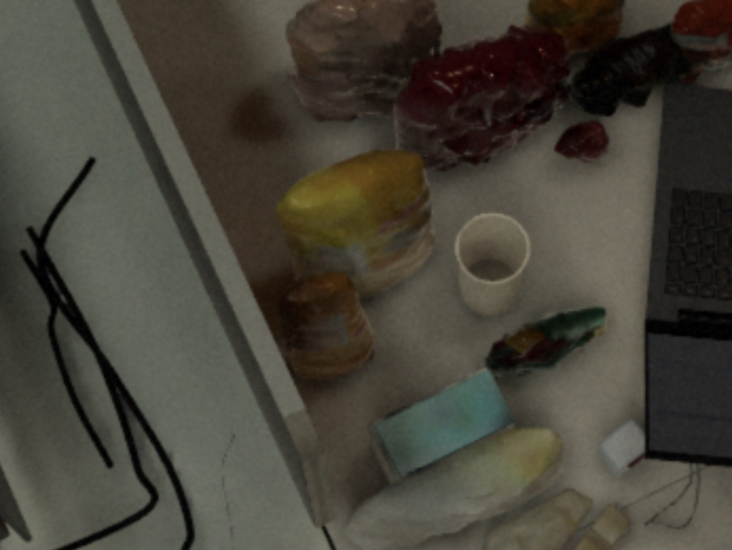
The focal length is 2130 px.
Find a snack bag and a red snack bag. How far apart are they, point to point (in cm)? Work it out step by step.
Snack bag: at (350, 32), depth ≈ 184.0 cm
Red snack bag: at (443, 113), depth ≈ 185.0 cm
Gap in the image plane ≈ 10.6 cm
Depth gap = 185.0 − 184.0 = 1.0 cm
Straight-line distance = √(gap in the image plane² + depth gap²) = √(10.6² + 1.0²) = 10.6 cm
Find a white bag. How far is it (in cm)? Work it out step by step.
Location: (540, 462)
Edge pixels: (353, 541), (562, 445)
Apparent size = √((562 − 353)² + (541 − 445)²) = 230 px
True size ≈ 19.8 cm
Depth = focal length × true size / apparent size = 2130 × 19.8 / 230 = 183.4 cm
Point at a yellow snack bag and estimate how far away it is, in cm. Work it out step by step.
Location: (371, 235)
Edge pixels: (287, 247), (431, 206)
Apparent size = √((431 − 287)² + (247 − 206)²) = 150 px
True size ≈ 12.6 cm
Depth = focal length × true size / apparent size = 2130 × 12.6 / 150 = 178.9 cm
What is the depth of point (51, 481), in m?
1.867
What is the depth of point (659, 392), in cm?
185.3
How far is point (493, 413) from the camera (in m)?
1.815
